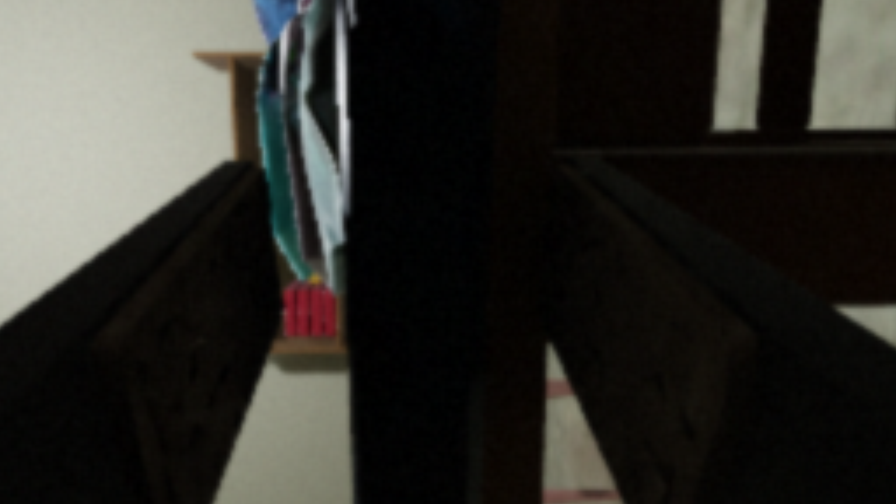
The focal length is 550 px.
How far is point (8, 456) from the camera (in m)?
0.029
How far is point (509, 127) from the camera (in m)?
0.102
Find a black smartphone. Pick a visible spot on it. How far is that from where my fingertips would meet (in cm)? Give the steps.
Where the fingertips would meet: at (410, 244), depth ≈ 8.2 cm
Black smartphone: at (439, 152), depth ≈ 5.2 cm
Forward = object depth - fingertip depth = 5.2 - 8.2 = -3.0 cm
Right of the fingertips ≈ 0.2 cm
Down from the fingertips ≈ -0.8 cm
Total distance = √(forward² + right² + down²) = √((-3.0)² + 0.2² + (-0.8)²) = 3.1 cm
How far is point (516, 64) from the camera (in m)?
0.100
